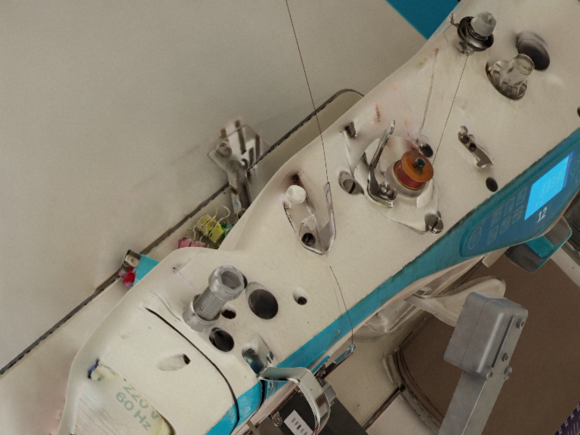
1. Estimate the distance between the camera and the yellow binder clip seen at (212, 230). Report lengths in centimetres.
~119.8 cm
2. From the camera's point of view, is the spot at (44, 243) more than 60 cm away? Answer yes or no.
yes
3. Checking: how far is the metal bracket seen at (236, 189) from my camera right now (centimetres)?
~122.8 cm
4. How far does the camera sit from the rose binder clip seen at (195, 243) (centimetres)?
~118.4 cm
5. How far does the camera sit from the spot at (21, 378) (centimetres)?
~107.6 cm
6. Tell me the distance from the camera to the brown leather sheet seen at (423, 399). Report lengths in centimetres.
~120.7 cm
